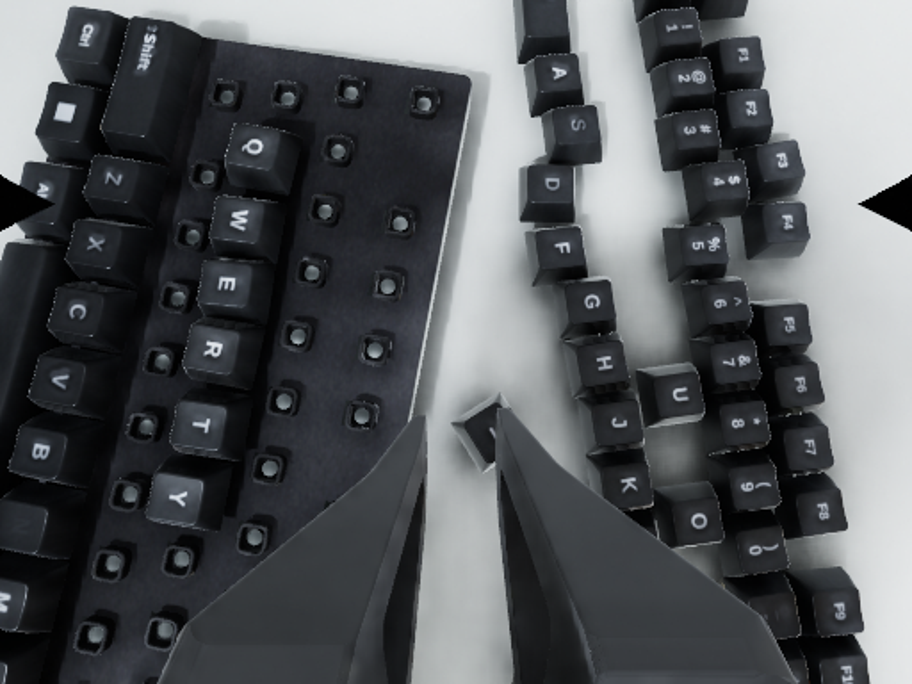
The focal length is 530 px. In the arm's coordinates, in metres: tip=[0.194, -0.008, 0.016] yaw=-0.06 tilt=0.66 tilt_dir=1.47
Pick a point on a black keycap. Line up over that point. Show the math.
Black keycap: pixel (553, 75)
Where the gripper would land: (457, 427)
Offset right in the image ≈ 0.030 m
Offset up in the image ≈ 0.110 m
Image right, in the arm's axes = (cos(yaw), sin(yaw)) = (cos(-0.06), sin(-0.06)) = (0.998, -0.060)
Image up, in the arm's axes = (-sin(yaw), cos(yaw)) = (0.060, 0.998)
Move = offset right × image right + offset up × image up = 0.030 × (0.998, -0.060) + 0.110 × (0.060, 0.998) = (0.037, 0.108) m
New position = tip + move = (0.194, -0.008) + (0.037, 0.108) = (0.231, 0.100) m
Length of the move = √(0.037² + 0.108²) = 0.114 m
Lined up before moving (within 0.02 m)? 0.114 ≥ 0.02, so no
